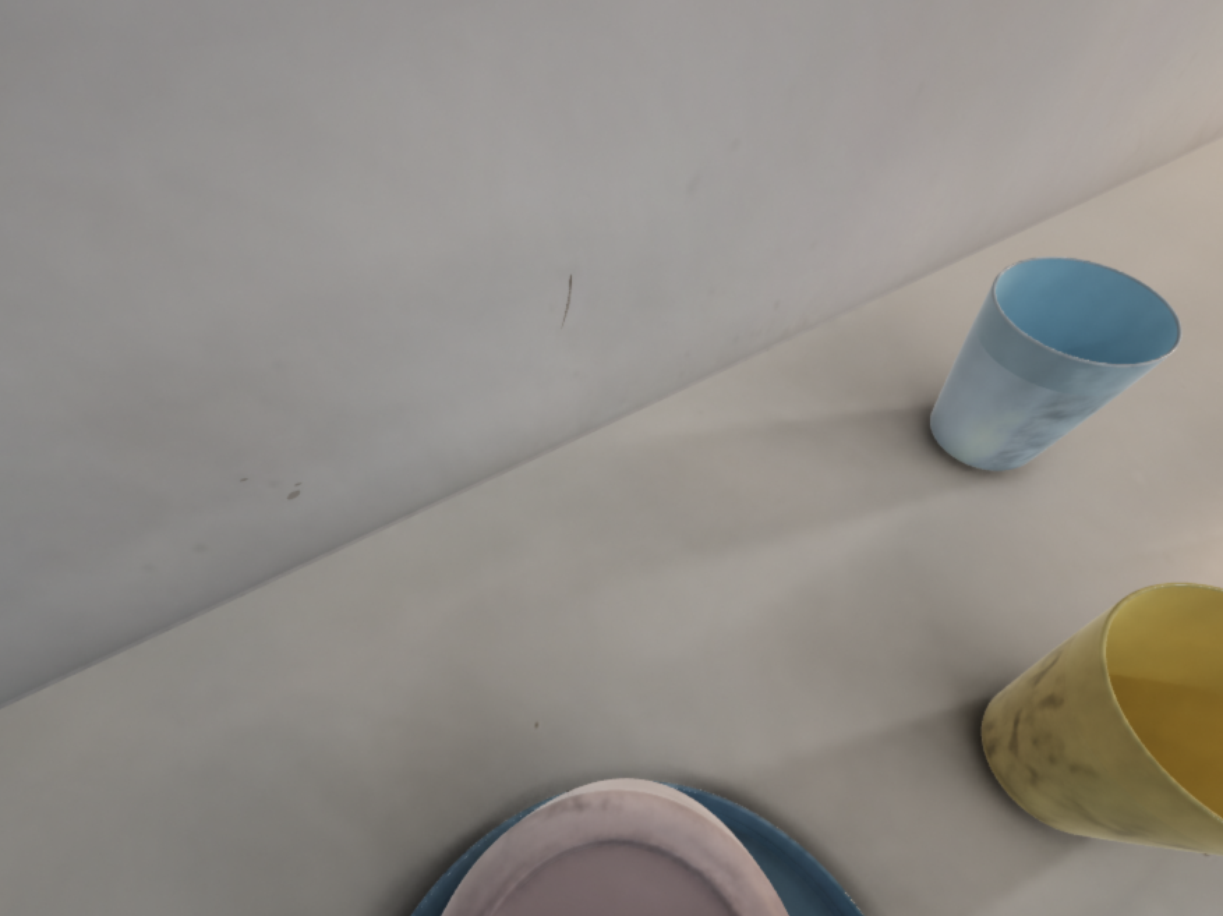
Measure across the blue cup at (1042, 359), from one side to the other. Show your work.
Real size ≈ 7.5 cm
Opposite edges: (989, 290), (1088, 418)
Size in pixels = √((1088 - 989)² + (418 - 290)²) = 162 px
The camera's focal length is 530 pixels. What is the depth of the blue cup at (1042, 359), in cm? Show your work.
Depth = focal length × real size / size in pixels = 530 × 7.5 / 162 = 24.5 cm
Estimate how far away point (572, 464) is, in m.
0.297
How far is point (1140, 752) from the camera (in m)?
0.141
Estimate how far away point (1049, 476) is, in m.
0.290
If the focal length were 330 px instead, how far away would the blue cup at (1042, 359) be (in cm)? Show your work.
Depth = focal length × real size / size in pixels = 330 × 7.5 / 162 = 15.3 cm
